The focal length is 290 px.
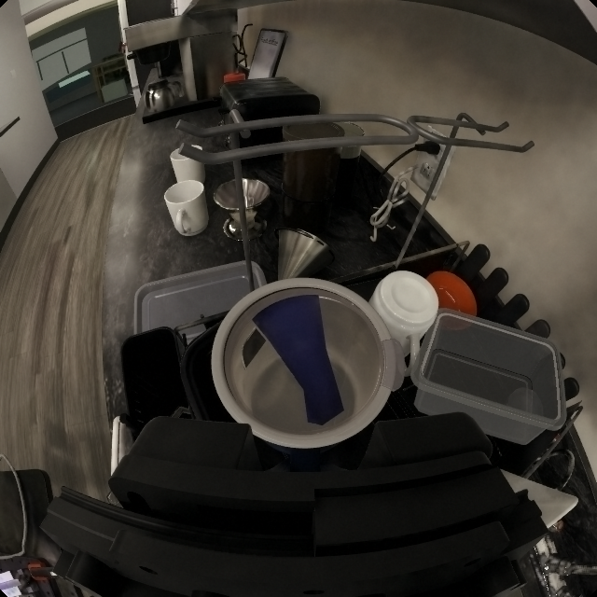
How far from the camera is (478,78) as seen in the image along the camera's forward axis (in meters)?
0.260

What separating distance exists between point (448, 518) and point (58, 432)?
1.718 metres

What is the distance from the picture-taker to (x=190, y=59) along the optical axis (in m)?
0.823

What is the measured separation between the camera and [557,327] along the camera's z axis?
0.276 metres

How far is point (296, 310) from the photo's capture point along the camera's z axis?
0.517 feet

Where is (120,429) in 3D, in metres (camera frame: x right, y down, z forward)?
(-0.132, 0.097, 0.170)

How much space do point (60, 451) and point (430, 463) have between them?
5.553 ft

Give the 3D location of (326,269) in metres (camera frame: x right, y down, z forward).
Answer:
(0.051, -0.053, 0.516)

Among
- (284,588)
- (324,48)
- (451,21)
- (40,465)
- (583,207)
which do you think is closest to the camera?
(284,588)

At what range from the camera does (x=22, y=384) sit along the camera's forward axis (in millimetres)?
1090

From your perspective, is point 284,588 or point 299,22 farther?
point 299,22

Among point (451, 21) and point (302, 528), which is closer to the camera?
point (302, 528)

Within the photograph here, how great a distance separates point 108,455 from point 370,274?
1.397m

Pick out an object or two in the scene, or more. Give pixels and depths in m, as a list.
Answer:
- translucent round lid [273, 351]: 0.146 m
- black dish rack [420, 261]: 0.342 m
- steel coffee carafe [156, 100]: 0.895 m
- cone coffee filter [293, 248]: 0.426 m
- translucent plastic container [491, 397]: 0.281 m

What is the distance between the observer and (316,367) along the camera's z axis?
135mm

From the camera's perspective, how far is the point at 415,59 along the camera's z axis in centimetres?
33.8

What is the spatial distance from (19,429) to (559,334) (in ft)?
7.058

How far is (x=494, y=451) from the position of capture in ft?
1.004
